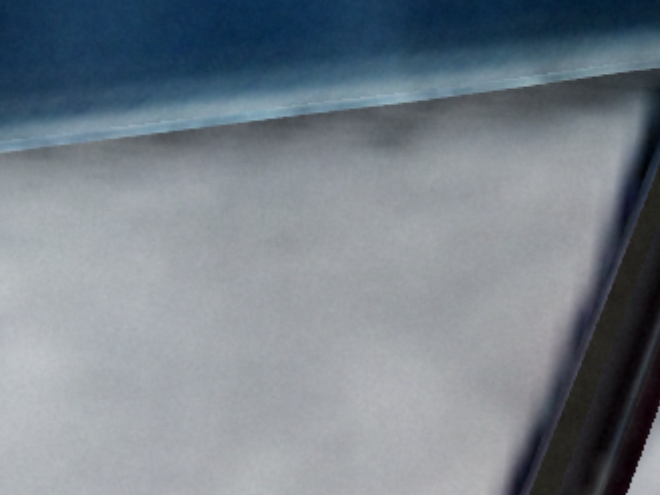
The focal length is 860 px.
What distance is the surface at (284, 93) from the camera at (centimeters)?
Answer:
6.8
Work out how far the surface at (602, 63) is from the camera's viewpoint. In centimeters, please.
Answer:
7.7
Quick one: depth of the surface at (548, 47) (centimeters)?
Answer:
7.4
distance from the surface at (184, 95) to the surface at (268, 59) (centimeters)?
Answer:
0.7
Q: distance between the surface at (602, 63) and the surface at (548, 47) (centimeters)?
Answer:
0.6
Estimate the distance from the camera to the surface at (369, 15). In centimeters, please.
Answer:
6.7
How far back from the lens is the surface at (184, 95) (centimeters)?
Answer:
6.6
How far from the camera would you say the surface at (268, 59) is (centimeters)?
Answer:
6.6
